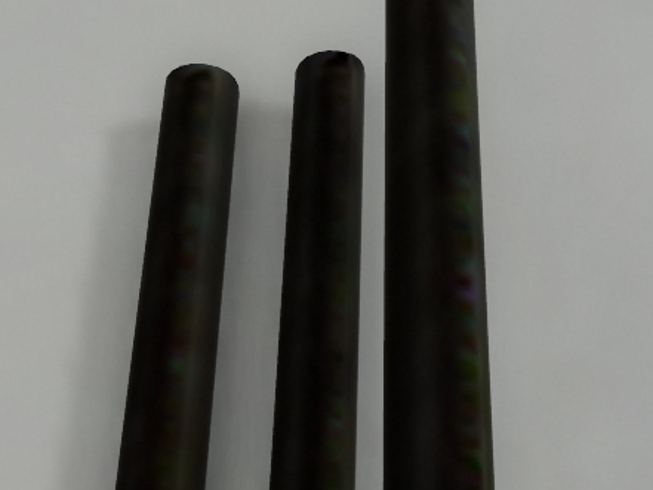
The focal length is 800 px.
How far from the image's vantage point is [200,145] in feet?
0.620

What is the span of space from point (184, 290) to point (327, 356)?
0.111 feet

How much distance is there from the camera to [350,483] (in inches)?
5.90

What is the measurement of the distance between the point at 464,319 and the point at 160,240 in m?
0.077

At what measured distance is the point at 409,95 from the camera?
0.497ft

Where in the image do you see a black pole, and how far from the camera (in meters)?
[455, 487], 0.113 meters

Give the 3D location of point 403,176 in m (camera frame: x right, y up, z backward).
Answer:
(0.014, 0.012, -0.144)

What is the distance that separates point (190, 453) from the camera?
155 mm

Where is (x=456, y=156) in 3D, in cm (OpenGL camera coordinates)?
(2.3, 1.5, -14.3)

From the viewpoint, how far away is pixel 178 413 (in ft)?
0.517

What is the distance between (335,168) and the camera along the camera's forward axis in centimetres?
18.3

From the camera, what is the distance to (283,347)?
16.6 centimetres

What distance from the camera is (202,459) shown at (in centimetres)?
15.7
